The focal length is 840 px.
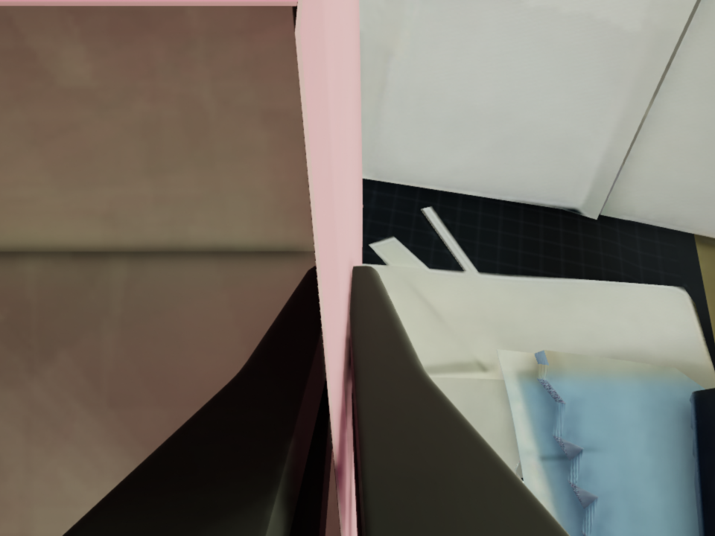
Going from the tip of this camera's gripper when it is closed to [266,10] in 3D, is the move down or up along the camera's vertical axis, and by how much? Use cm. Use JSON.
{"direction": "up", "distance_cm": 5.5}

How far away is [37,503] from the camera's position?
183 millimetres

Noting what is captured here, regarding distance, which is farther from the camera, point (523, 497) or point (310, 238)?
point (310, 238)

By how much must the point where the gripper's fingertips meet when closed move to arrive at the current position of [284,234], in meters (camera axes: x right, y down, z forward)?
(-0.017, -0.013, 0.093)

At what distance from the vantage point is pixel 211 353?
206mm

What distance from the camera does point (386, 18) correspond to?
33.5 cm

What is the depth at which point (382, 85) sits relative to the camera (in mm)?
357

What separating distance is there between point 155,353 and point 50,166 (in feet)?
0.167

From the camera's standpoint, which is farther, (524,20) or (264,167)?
(524,20)

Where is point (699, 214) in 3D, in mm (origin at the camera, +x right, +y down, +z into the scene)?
(159, -25, 390)

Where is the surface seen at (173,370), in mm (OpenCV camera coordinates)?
(-44, 24, 203)

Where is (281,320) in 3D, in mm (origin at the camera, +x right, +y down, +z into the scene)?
(-9, 6, 102)

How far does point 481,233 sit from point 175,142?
0.209 m

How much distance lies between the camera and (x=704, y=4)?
1.053 ft

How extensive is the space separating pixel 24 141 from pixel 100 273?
0.137 feet

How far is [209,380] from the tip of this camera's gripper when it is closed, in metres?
0.085

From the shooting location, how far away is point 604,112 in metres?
0.358

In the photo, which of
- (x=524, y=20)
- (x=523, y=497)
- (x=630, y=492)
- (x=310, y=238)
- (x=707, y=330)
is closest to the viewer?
(x=523, y=497)

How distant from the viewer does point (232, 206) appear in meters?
0.211

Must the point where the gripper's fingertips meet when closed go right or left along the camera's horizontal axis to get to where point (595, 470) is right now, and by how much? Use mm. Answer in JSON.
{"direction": "right", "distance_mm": 77}

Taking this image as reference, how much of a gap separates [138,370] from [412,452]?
0.140 metres

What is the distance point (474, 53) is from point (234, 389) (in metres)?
0.282

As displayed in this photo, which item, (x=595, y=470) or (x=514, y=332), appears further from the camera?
(x=514, y=332)

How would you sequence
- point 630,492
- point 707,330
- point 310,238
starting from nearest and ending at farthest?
point 310,238, point 630,492, point 707,330

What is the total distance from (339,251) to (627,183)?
0.330 metres

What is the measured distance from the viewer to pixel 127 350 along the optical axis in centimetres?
20.7

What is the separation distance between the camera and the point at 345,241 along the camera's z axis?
3.93 inches
